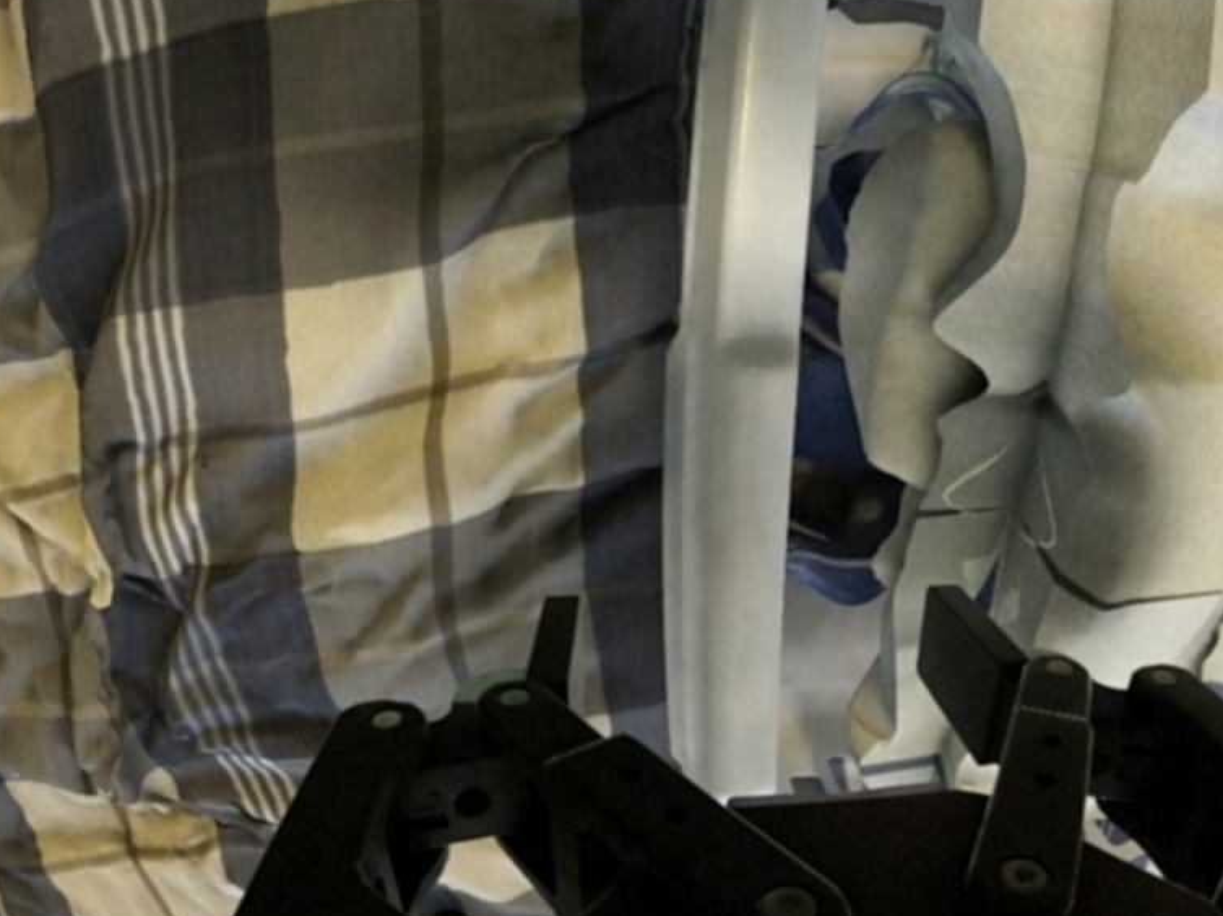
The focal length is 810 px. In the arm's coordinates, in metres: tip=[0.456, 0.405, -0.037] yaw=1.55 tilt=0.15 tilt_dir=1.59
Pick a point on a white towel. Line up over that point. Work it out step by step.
White towel: at (1144, 296)
Where the gripper would land: (714, 568)
Error right in the picture ≈ 0.114 m
Error up in the picture ≈ 0.072 m
Picture right, in the arm's axes = (cos(yaw), sin(yaw)) = (cos(1.55), sin(1.55)) = (0.021, 1.000)
Picture up, in the arm's axes = (-sin(yaw), cos(yaw)) = (-1.000, 0.021)
Move = error right · picture right + error up · picture up = 0.114 · (0.021, 1.000) + 0.072 · (-1.000, 0.021) = (-0.070, 0.116) m
Target = tip + move = (0.456, 0.405) + (-0.070, 0.116) = (0.386, 0.521) m
Length of the move = √((-0.070)² + 0.116²) = 0.135 m
Lined up already (within 0.02 m)? 0.135 ≥ 0.02, so no
